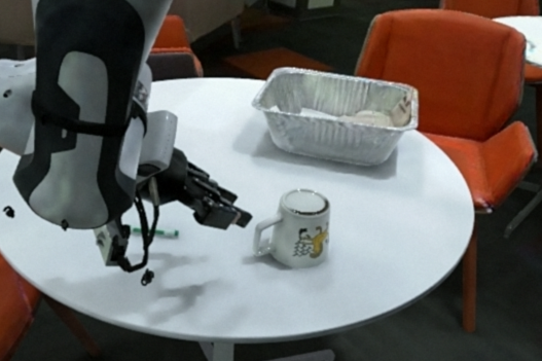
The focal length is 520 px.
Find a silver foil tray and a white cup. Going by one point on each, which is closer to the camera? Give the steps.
Silver foil tray: pixel (347, 98), depth ≈ 120.0 cm
White cup: pixel (301, 243), depth ≈ 75.4 cm
Comparison: 75.4 < 120.0
Closer: white cup
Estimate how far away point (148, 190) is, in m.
0.602
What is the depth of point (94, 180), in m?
0.403
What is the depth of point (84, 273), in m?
0.740
